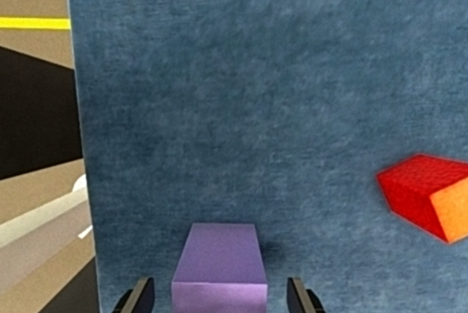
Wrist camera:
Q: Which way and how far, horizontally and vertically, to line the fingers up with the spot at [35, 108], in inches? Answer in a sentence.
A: Jog 9.2 inches to the left and 4.7 inches up.
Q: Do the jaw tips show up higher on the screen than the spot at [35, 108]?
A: No.
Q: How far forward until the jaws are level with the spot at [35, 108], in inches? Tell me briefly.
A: Close to 4.3 inches.
